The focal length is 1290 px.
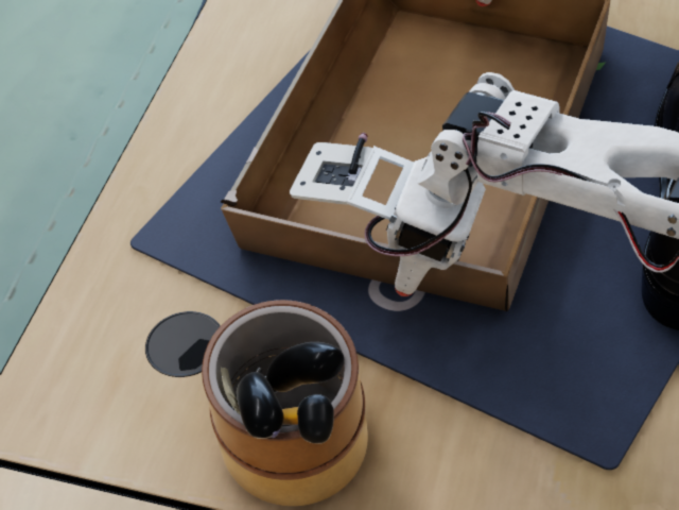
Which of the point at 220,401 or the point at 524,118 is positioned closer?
the point at 524,118

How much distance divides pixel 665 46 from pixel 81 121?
4.180ft

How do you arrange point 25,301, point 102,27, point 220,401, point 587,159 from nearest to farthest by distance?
point 587,159 → point 220,401 → point 25,301 → point 102,27

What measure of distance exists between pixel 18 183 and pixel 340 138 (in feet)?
3.78

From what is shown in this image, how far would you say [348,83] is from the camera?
1.03 meters

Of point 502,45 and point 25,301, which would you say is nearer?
point 502,45

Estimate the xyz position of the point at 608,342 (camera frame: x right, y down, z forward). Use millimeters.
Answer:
(181, 59, 867)

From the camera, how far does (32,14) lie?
7.553 feet

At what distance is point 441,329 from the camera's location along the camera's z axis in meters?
0.88

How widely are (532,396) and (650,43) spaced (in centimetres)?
35.9

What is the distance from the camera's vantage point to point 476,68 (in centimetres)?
104.1

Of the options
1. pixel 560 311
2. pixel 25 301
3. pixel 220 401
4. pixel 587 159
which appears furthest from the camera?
pixel 25 301

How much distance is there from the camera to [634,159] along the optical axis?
71.3 centimetres

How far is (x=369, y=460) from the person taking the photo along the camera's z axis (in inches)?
32.56

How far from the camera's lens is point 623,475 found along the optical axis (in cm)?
80.6

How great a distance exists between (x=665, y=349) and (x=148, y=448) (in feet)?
1.15

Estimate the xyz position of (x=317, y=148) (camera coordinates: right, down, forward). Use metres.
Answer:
(-0.014, -0.070, 0.843)

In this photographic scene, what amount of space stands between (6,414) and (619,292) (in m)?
0.43

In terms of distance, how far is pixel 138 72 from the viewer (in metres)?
2.18

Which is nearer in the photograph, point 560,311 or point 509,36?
point 560,311

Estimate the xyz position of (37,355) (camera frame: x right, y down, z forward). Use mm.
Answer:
(-211, 70, 901)

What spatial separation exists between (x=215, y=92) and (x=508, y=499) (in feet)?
1.43

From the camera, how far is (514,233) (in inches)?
36.57
